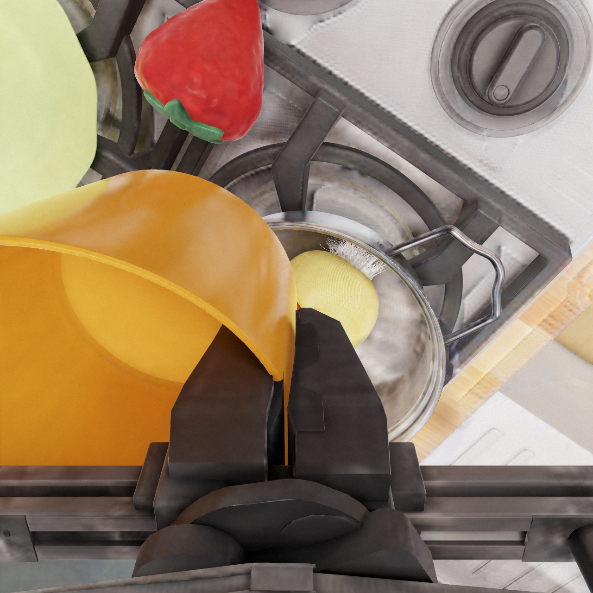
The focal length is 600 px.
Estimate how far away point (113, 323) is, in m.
0.160
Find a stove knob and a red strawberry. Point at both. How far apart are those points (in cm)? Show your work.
Stove knob: pixel (508, 70), depth ≈ 17.5 cm
Red strawberry: pixel (192, 68), depth ≈ 17.0 cm
Difference in the image plane ≈ 9.1 cm
Depth difference = 17.5 − 17.0 = 0.5 cm
Distance = √(difference in the image plane² + depth difference²) = √(9.1² + 0.5²) = 9.1 cm
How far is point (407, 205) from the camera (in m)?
0.224
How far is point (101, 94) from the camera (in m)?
0.225
